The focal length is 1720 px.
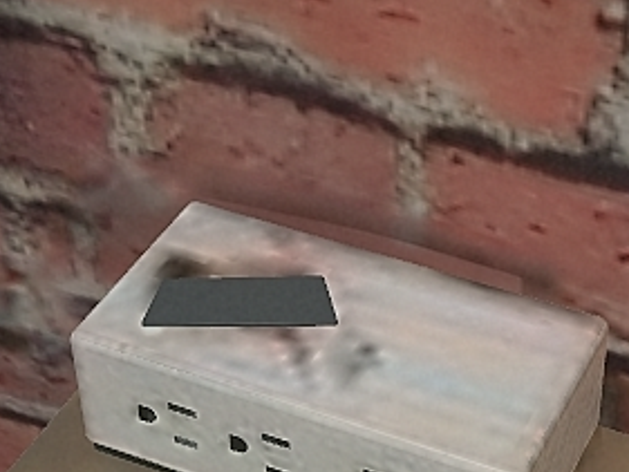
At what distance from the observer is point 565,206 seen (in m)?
0.501

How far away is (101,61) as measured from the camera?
546 millimetres

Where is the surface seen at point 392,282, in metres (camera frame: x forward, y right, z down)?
(0.506, 0.023, 0.014)

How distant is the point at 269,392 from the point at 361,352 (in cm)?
3.0

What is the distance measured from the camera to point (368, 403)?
46.7 cm

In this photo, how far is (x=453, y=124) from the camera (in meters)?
0.502

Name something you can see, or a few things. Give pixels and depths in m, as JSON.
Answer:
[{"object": "white box", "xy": [502, 381], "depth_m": 0.472}]

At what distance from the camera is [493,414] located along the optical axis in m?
0.461

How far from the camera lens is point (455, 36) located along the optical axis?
483mm

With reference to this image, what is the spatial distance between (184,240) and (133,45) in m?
0.063

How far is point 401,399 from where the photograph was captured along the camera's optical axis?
1.534ft

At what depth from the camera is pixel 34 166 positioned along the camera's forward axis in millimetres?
589

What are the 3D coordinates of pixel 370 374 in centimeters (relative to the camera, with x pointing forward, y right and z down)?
(47.6, 1.6, 3.8)
